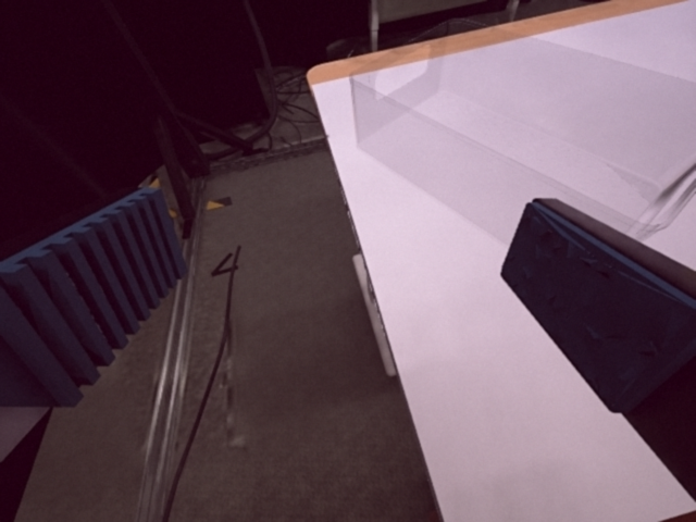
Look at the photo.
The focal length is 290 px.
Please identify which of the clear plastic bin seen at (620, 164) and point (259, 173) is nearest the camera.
clear plastic bin seen at (620, 164)
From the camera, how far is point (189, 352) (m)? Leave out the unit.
0.855
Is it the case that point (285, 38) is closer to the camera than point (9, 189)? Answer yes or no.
no
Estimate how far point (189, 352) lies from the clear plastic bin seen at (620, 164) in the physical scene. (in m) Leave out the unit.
1.002
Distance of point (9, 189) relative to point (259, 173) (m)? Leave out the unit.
0.736
